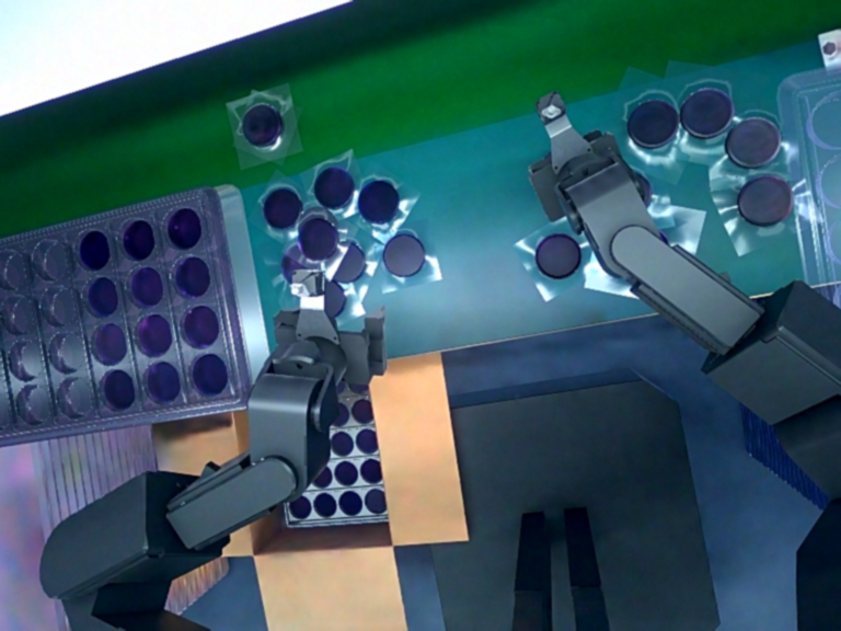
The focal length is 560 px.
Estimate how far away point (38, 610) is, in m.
1.17
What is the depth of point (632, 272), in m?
0.54
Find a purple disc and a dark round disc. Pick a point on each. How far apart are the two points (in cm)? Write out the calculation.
Purple disc: pixel (117, 348), depth ~ 87.3 cm
Dark round disc: pixel (416, 264), depth ~ 80.3 cm
Gap in the image plane ~ 47.9 cm
Depth gap = 87.3 - 80.3 = 7.0 cm
Straight-line distance = sqrt(gap in the image plane**2 + depth gap**2) = sqrt(47.9**2 + 7.0**2) = 48.4 cm
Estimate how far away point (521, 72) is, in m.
0.78
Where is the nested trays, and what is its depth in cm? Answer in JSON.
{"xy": [246, 267], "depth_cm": 85.0}
